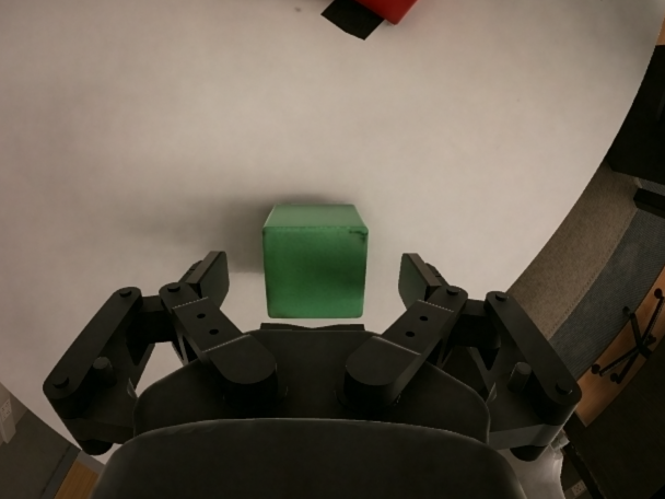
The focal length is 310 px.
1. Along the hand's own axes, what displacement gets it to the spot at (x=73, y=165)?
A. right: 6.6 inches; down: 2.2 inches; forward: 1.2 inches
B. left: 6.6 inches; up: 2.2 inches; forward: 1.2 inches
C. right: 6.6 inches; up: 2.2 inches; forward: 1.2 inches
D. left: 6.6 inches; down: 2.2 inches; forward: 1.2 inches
B. left: 6.6 inches; up: 2.2 inches; forward: 1.2 inches
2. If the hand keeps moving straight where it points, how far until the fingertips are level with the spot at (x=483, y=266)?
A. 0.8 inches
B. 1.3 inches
B. 1.3 inches
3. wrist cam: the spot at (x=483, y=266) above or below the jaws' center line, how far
down: 0.7 inches
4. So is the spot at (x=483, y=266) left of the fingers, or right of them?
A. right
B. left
A. right
